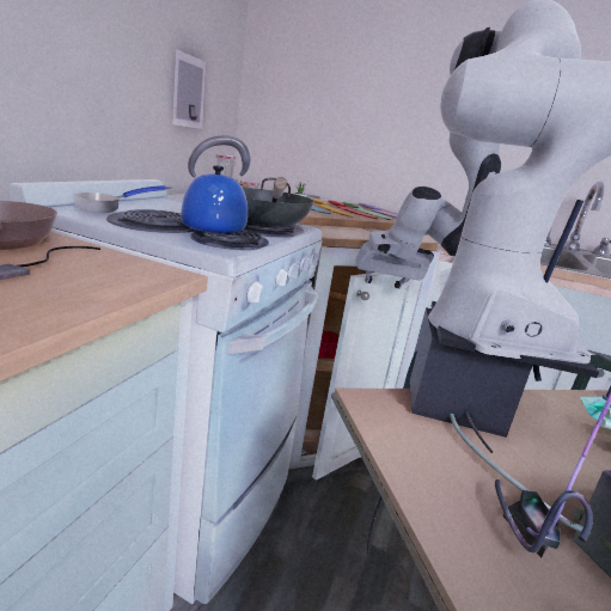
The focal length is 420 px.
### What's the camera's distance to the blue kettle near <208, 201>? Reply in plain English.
It's about 87.1 cm away.

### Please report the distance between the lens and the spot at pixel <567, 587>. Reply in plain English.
Roughly 44.3 cm.

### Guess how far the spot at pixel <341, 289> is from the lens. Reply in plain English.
Approximately 224.8 cm.

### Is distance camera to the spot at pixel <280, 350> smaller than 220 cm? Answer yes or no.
yes

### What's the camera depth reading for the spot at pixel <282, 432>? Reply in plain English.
Roughly 124.1 cm.

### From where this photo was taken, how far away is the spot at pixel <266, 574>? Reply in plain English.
It's 121.8 cm away.

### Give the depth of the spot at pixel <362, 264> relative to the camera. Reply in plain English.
About 115.5 cm.

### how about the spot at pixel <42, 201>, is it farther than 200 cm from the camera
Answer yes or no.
no

